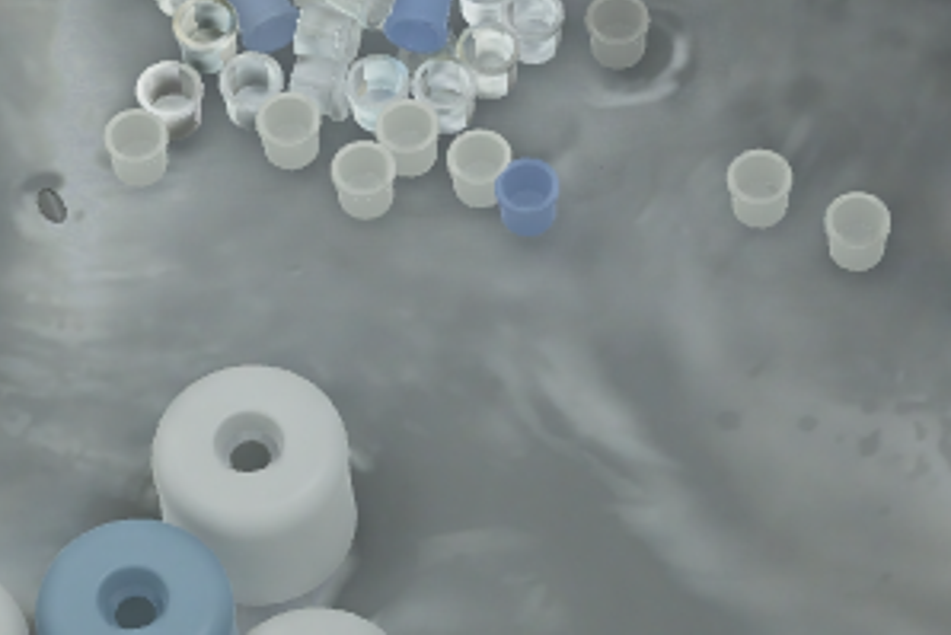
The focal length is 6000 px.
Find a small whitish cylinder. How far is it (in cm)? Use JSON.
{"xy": [161, 90], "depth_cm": 186.1}
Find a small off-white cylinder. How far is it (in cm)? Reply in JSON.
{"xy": [362, 170], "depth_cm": 184.4}
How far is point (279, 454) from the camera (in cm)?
174.1
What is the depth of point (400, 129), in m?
1.851
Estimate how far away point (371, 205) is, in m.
1.832
